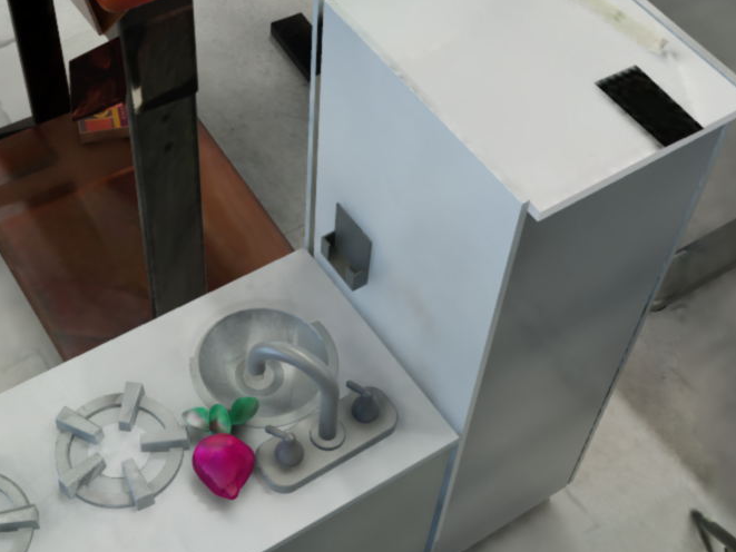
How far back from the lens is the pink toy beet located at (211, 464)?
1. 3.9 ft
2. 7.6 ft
1
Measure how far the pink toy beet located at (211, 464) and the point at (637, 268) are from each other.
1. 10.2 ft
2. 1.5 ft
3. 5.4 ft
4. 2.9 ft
2
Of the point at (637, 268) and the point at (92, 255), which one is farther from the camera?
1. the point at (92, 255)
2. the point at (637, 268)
1
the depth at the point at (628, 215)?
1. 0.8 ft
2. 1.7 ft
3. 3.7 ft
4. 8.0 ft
3
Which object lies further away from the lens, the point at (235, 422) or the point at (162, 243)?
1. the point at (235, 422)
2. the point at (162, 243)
2
